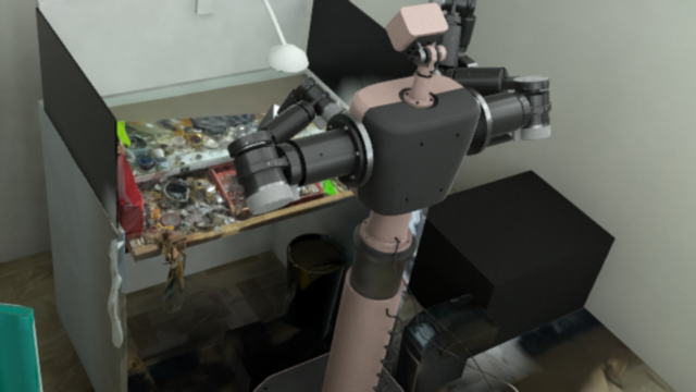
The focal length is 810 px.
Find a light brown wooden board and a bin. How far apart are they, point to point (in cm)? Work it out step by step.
Light brown wooden board: pixel (240, 228), depth ≈ 226.1 cm
Bin: pixel (315, 289), depth ≈ 284.3 cm
Gap in the image plane ≈ 30.2 cm
Depth gap = 284.3 - 226.1 = 58.2 cm
Total distance = √(gap in the image plane² + depth gap²) = √(30.2² + 58.2²) = 65.6 cm
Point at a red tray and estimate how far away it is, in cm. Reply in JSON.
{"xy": [240, 212], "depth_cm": 228.4}
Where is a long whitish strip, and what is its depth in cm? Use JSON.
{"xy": [113, 304], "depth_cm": 211.3}
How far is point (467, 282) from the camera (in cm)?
301.3
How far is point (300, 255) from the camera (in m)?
2.873
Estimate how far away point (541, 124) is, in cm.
204.4
